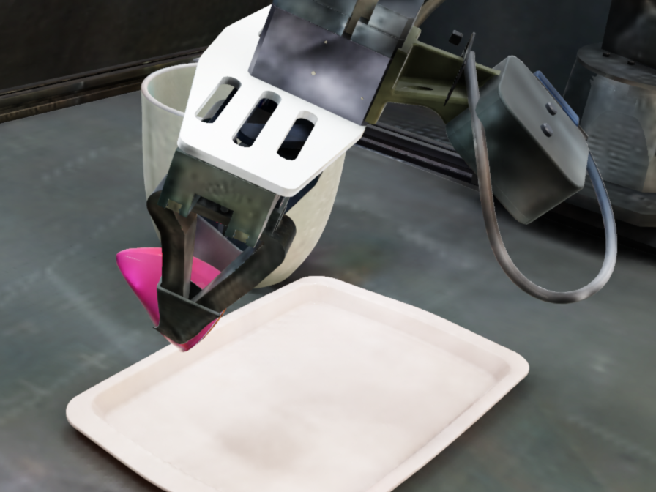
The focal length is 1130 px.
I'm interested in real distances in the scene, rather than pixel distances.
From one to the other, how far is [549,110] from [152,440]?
0.237 meters

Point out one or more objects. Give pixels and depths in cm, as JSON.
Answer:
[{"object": "rectangular tray", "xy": [302, 367], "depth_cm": 59.3}]

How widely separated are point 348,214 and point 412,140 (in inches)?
5.43

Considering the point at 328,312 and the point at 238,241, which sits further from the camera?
the point at 328,312

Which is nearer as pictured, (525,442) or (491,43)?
(525,442)

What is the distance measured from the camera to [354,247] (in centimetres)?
74.6

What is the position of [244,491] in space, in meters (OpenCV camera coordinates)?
(-0.036, 0.108, 0.490)

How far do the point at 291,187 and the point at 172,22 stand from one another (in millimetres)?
732

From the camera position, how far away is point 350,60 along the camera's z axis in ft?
1.304

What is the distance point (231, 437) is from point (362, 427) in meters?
0.065

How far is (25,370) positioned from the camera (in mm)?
561

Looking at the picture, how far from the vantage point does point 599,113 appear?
0.793m

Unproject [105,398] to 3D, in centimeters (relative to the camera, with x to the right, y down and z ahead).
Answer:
(-10.6, 7.3, 53.2)

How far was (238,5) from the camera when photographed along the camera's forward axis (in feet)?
3.686

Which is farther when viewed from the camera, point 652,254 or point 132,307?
point 652,254

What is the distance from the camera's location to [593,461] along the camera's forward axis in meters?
0.549

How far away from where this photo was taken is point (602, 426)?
579 millimetres

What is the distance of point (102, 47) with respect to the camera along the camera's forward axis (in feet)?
3.283
